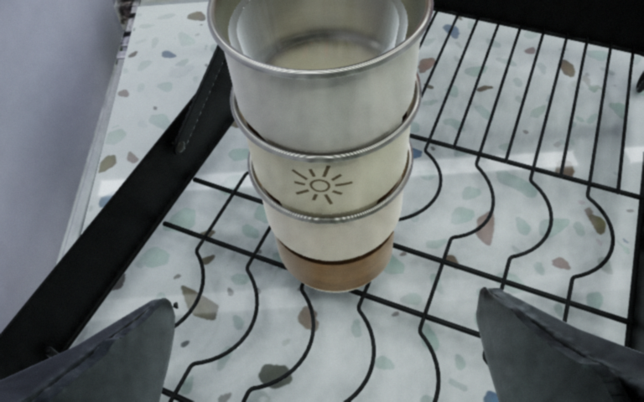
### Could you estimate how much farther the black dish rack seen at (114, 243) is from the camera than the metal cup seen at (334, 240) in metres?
about 0.052 m

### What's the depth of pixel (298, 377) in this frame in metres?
about 0.295 m

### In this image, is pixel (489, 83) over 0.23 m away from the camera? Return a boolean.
true

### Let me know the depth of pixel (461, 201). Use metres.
about 0.362 m

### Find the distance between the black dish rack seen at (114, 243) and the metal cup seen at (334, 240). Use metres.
about 0.133 m

